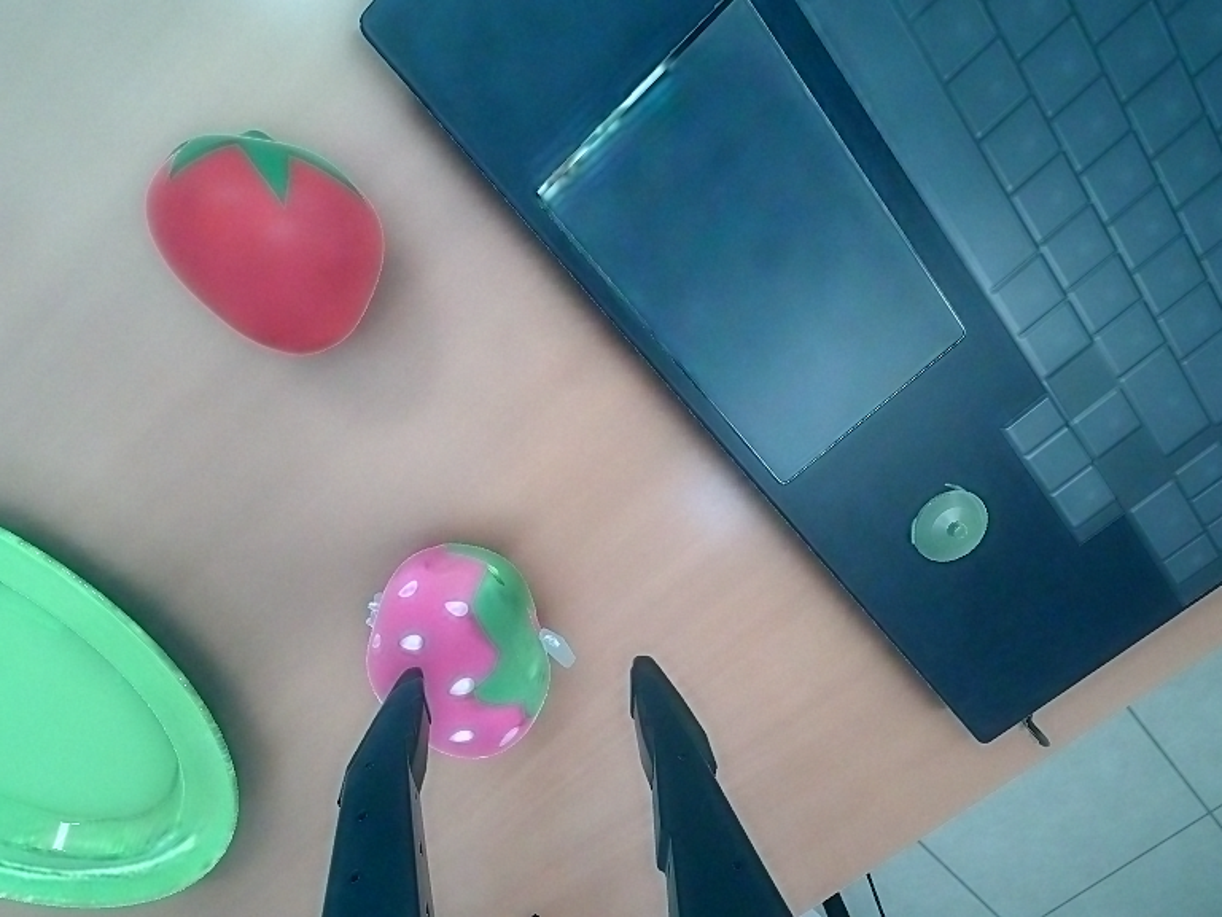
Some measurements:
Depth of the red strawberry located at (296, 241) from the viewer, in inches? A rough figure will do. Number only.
5
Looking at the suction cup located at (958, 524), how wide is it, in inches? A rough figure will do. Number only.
1
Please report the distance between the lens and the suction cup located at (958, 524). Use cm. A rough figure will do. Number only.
17
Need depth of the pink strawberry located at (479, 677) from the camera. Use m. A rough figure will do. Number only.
0.16
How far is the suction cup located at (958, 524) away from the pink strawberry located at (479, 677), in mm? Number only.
172
